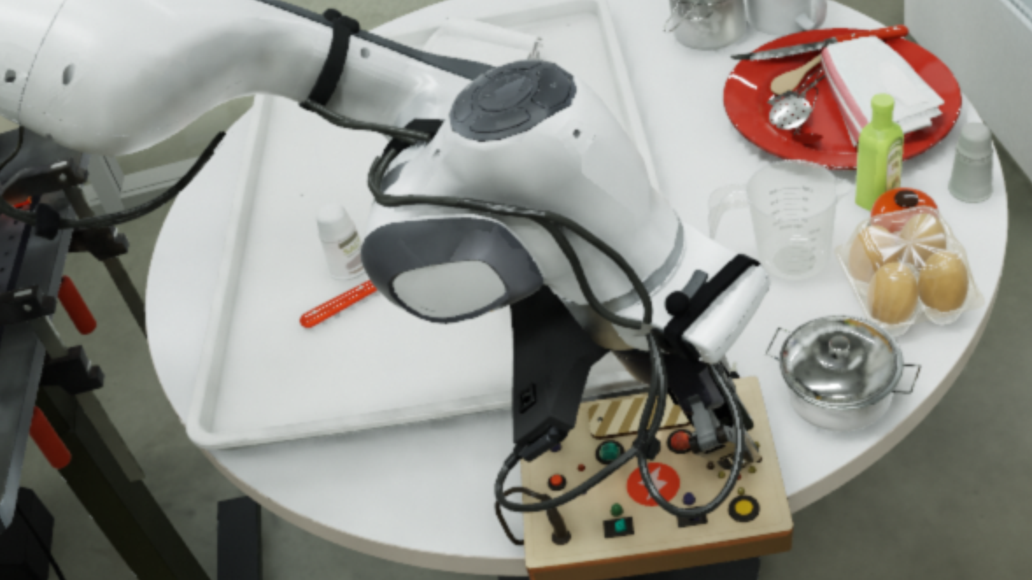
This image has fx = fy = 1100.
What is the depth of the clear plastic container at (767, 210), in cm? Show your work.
True size ~ 11.3 cm
Edges: (712, 192), (833, 232)
Apparent size = sqrt((833 - 712)**2 + (232 - 192)**2) = 127 px
Distance = focal length * true size / apparent size = 1100 * 11.3 / 127 = 97.9 cm
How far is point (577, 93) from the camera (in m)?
0.580
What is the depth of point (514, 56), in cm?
125.8
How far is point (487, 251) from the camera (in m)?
0.607
